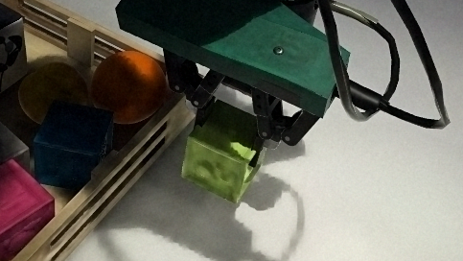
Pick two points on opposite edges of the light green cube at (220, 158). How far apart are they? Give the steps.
Real span ≈ 7.3 cm
Edge pixels: (205, 188), (244, 111)
Span in the image = √((244 − 205)² + (188 − 111)²) = 86 px
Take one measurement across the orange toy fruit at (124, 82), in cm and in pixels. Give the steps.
Real span ≈ 6.8 cm
Edge pixels: (99, 63), (157, 109)
Span in the image = √((157 − 99)² + (109 − 63)²) = 74 px
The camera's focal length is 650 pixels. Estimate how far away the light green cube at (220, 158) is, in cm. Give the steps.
Depth = focal length × real span / span in the image = 650 × 7.3 / 86 = 55.2 cm
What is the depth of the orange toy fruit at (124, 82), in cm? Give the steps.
Depth = focal length × real span / span in the image = 650 × 6.8 / 74 = 59.7 cm
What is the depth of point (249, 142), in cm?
53.4
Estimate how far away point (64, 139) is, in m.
0.541
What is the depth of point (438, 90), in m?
0.271
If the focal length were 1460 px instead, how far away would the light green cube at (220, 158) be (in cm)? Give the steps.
Depth = focal length × real span / span in the image = 1460 × 7.3 / 86 = 123.9 cm
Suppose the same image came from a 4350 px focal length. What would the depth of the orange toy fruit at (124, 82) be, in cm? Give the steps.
Depth = focal length × real span / span in the image = 4350 × 6.8 / 74 = 399.7 cm
